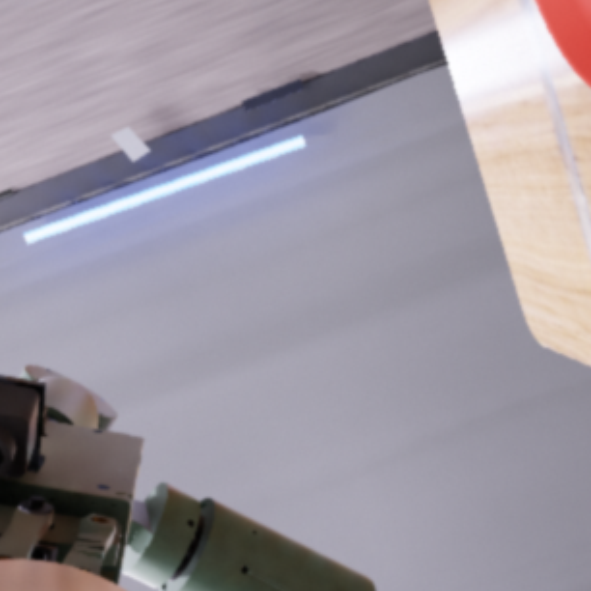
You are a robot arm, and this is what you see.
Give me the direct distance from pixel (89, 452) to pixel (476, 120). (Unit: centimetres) 62.5 centimeters
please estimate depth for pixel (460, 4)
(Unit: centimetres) 85.0 centimeters
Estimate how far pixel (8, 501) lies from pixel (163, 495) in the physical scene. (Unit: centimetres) 24.1 centimeters
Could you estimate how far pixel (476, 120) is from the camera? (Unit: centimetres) 91.2 centimeters
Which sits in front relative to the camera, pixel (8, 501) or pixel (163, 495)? Pixel (8, 501)
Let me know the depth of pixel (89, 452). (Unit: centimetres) 36.7 centimeters
